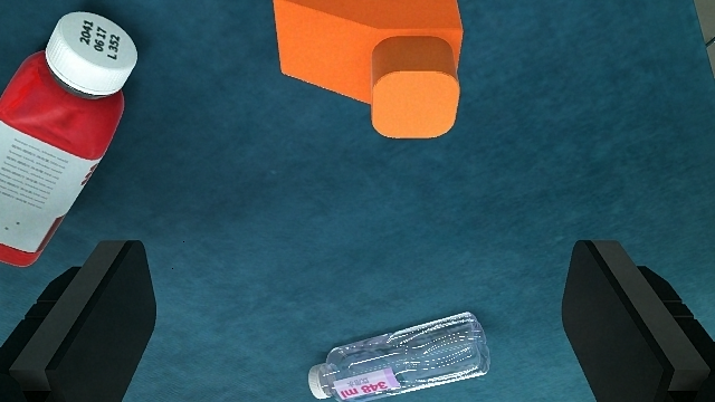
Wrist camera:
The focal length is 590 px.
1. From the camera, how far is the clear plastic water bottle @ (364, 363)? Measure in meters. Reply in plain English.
Approximately 0.564 meters.
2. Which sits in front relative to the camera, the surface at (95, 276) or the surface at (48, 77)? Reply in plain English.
The surface at (95, 276) is closest.
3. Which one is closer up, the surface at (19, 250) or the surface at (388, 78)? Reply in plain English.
I'd say the surface at (388, 78).
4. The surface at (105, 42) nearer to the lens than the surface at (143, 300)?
Nope.
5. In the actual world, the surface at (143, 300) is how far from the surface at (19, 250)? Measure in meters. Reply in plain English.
Around 0.327 meters, point to point.
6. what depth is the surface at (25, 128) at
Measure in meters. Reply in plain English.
Its depth is about 0.309 meters.
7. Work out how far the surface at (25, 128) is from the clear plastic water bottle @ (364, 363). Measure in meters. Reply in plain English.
About 0.367 meters.
